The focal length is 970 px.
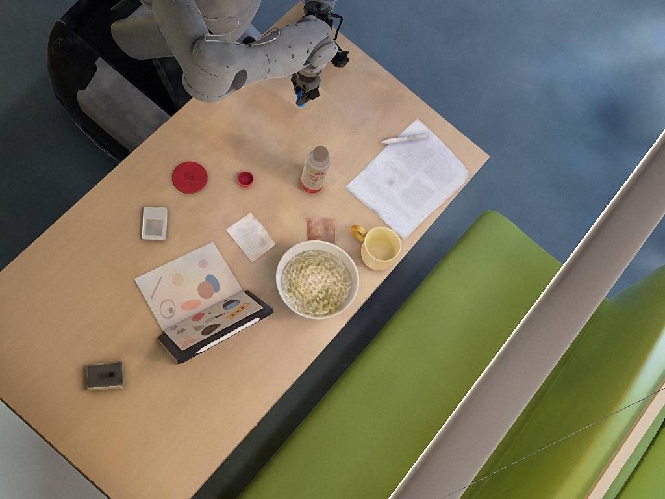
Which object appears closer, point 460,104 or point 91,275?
point 91,275

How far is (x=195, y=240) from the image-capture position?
8.127 ft

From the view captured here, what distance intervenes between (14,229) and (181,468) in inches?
50.40

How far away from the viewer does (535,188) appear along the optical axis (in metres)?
3.509

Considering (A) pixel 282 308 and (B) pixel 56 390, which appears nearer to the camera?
(B) pixel 56 390

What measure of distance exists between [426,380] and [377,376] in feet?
0.461

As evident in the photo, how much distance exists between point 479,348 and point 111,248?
42.14 inches

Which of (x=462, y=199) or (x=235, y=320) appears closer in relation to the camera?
(x=235, y=320)

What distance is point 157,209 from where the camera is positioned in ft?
8.143

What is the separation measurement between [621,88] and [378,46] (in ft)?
3.095

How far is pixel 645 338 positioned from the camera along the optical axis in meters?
2.331

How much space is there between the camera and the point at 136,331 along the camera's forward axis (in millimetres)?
2372

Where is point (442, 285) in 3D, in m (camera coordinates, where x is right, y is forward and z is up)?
(0.320, 2.832, -0.105)

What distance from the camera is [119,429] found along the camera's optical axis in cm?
228.4

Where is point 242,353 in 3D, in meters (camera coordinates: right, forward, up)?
(-0.221, 2.389, -0.256)

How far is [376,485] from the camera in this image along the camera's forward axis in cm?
260.1

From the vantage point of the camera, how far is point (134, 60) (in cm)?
308.8

